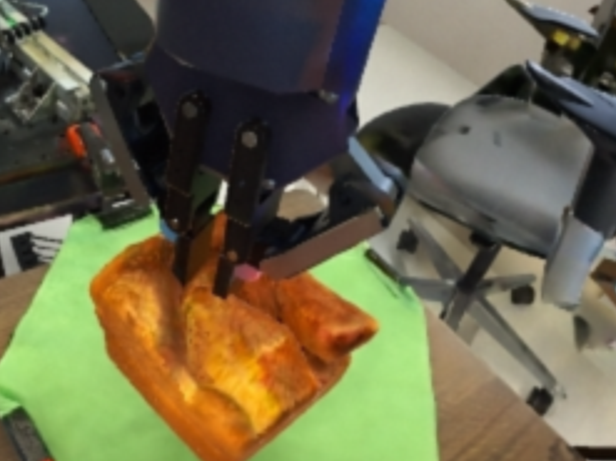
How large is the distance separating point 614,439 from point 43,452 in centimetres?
142.2

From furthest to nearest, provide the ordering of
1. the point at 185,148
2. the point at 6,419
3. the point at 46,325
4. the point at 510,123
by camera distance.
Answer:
the point at 510,123, the point at 46,325, the point at 6,419, the point at 185,148

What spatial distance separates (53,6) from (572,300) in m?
0.974

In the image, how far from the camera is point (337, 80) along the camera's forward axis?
0.157m

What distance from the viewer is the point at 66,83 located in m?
0.459

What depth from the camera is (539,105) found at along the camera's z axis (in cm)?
120.7

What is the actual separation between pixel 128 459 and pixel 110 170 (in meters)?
0.218

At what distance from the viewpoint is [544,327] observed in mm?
1484

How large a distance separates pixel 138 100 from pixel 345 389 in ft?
0.824

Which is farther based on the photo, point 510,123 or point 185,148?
point 510,123

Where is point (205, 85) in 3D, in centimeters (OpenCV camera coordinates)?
(-3.6, -5.0, 17.9)

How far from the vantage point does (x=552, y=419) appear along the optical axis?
1.235 m

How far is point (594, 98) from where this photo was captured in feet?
2.271

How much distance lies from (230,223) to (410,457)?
22.7 cm

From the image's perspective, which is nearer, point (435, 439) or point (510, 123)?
point (435, 439)

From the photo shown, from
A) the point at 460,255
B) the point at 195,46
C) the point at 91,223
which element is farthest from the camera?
the point at 460,255

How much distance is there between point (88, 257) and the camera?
39.1 cm

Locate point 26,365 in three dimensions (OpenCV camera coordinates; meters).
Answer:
(-0.183, 0.091, 0.312)

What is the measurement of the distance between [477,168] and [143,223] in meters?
0.750

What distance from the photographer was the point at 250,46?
0.455ft

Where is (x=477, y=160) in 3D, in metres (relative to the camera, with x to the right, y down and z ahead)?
(0.338, -0.135, 1.027)

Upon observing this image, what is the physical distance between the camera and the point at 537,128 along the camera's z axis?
3.911ft

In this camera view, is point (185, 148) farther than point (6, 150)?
No
